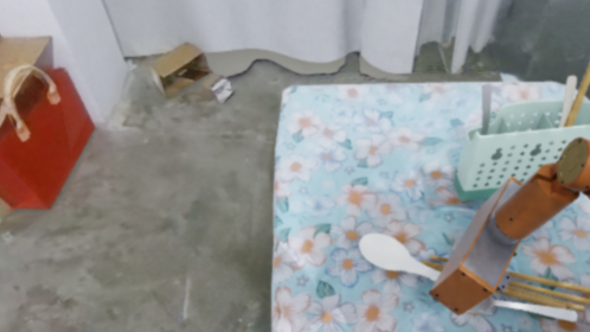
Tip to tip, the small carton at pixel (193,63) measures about 0.7 ft.
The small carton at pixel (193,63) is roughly 0.4 ft across.
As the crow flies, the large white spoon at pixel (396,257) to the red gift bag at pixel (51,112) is 4.0 ft.
